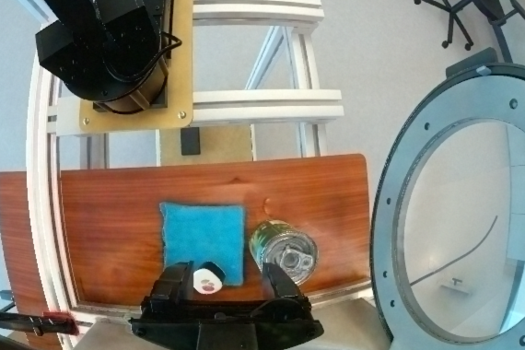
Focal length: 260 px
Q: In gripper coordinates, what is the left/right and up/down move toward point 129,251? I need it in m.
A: 0.136 m left, 0.055 m down
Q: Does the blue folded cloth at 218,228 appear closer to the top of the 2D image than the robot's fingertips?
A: Yes
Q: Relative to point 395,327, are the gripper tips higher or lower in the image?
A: Higher
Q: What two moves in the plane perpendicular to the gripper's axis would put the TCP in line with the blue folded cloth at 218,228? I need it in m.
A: 0.013 m left, 0.017 m down
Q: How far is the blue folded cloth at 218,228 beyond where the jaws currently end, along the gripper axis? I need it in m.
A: 0.148 m
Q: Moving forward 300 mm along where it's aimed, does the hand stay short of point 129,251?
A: No
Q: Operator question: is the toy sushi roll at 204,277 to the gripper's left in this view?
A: Yes
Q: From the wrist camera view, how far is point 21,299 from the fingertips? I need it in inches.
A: 16.3 in
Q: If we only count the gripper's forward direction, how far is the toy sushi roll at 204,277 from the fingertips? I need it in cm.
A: 10.8 cm
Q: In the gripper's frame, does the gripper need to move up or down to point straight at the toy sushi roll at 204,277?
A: Down
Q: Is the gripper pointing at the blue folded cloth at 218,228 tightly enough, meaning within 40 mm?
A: Yes
